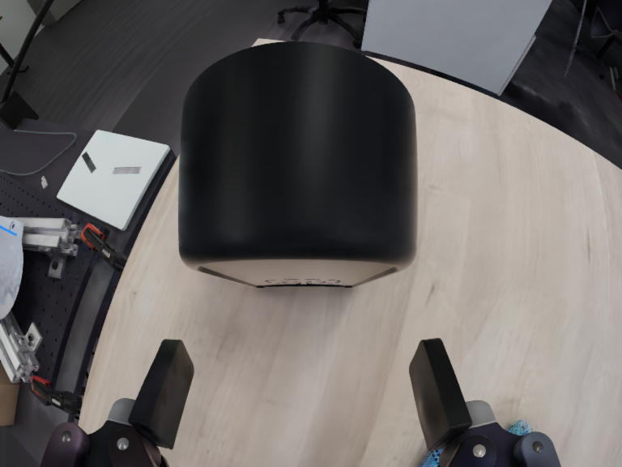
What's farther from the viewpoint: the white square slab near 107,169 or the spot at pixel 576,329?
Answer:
white square slab near 107,169
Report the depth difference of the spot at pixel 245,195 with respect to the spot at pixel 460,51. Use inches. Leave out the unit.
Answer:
-44.9
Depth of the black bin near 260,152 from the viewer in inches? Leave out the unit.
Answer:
2.7
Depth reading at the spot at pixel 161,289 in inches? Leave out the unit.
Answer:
8.7
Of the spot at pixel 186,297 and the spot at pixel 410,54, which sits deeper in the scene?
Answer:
spot at pixel 410,54
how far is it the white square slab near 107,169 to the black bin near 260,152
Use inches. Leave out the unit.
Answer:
18.9
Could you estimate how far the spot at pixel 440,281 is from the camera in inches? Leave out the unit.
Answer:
8.7
